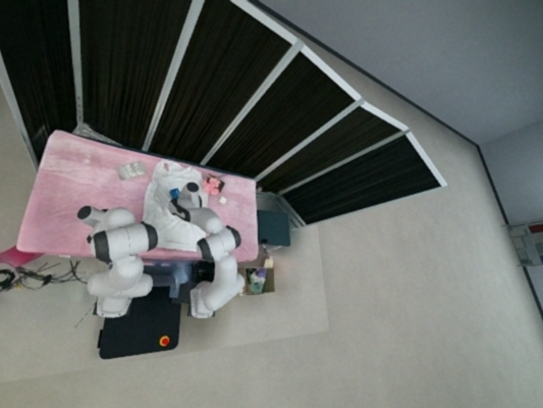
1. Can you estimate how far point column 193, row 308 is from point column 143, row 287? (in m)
Measured in 3D, the distance from point column 143, row 287 to point column 193, row 308 is 0.52 metres.
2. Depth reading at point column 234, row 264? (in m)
The range from the camera to point column 234, row 264 is 1.16 metres.
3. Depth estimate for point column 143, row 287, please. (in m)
Looking through the camera, point column 143, row 287 is about 1.10 metres away.
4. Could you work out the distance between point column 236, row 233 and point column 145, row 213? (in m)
A string stretched from point column 236, row 233 to point column 145, row 213 would measure 0.74 metres.
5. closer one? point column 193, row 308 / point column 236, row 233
In the depth comparison of point column 193, row 308 and point column 236, row 233, the closer one is point column 236, row 233.
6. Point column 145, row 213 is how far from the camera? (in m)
Point column 145, row 213 appears at a camera distance of 1.57 metres.
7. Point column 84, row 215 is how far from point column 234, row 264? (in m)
Point column 84, row 215 lies at a distance from point column 234, row 264 of about 0.73 metres.
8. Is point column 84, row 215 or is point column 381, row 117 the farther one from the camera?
Ranking point column 84, row 215 and point column 381, row 117 by depth, the farther comes out as point column 381, row 117.
